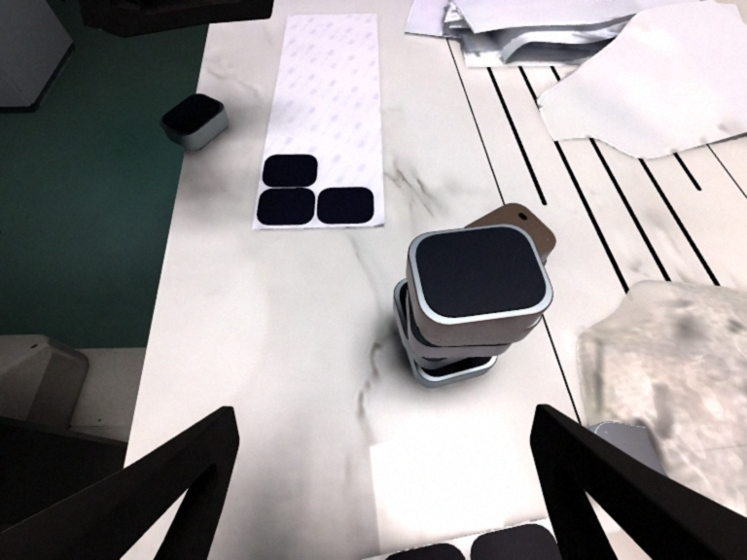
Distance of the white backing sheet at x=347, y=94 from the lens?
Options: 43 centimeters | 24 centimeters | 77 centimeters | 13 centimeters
43 centimeters
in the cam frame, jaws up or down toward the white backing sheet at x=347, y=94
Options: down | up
up
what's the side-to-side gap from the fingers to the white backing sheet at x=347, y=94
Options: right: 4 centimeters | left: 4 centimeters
left: 4 centimeters
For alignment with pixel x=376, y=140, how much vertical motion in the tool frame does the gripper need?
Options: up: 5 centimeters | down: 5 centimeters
up: 5 centimeters
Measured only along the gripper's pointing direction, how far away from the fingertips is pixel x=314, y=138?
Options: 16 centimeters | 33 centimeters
33 centimeters
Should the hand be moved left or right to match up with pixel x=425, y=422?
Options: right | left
right
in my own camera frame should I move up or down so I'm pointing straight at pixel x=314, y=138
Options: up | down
up
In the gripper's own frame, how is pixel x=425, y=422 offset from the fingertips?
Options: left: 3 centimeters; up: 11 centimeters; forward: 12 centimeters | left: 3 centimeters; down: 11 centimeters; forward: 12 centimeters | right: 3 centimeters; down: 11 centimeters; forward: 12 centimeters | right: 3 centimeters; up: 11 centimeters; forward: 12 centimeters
right: 3 centimeters; down: 11 centimeters; forward: 12 centimeters
